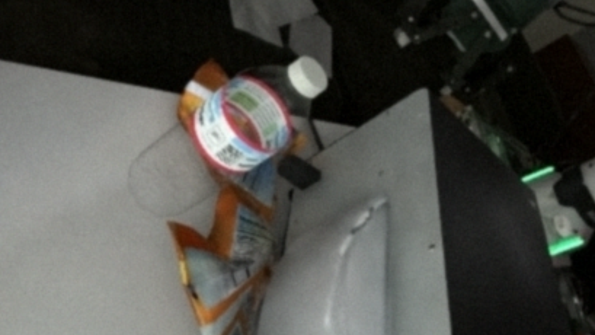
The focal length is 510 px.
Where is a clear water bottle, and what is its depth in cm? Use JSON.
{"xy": [200, 168], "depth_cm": 38.1}
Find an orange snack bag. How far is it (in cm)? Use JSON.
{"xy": [229, 310], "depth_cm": 38.5}
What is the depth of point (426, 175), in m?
0.412
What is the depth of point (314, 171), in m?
0.522
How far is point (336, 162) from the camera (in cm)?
51.8
